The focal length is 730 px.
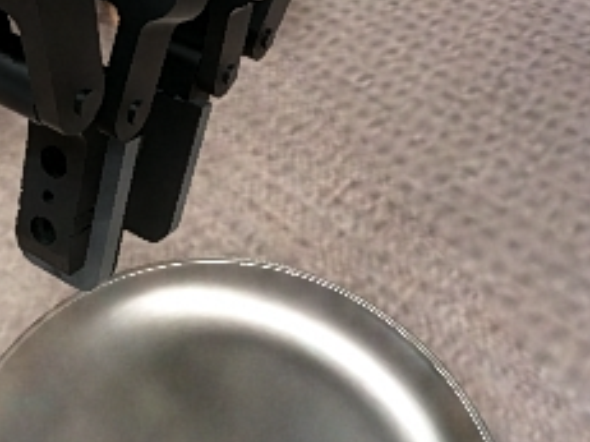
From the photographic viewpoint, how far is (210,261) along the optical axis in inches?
8.93

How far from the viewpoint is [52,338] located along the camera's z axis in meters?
0.21

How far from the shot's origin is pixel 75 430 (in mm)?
198

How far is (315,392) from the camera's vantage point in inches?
8.55

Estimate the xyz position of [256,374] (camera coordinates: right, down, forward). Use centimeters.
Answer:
(-1.2, 4.4, 21.8)

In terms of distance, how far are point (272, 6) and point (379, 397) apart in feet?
0.37

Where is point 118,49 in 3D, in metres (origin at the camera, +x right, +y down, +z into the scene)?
(-0.030, -0.029, 0.121)

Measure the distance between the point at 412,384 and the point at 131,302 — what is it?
0.273ft

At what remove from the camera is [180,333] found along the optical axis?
0.22m

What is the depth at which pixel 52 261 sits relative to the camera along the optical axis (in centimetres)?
14.4

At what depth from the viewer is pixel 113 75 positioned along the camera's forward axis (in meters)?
0.12

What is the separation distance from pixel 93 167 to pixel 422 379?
0.395 ft

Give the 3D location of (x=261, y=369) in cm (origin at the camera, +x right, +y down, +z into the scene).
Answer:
(-1.1, 4.3, 21.9)

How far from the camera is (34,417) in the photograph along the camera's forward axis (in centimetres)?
19.7

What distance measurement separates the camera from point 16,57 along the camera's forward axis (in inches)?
4.25

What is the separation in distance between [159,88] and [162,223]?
0.03 metres
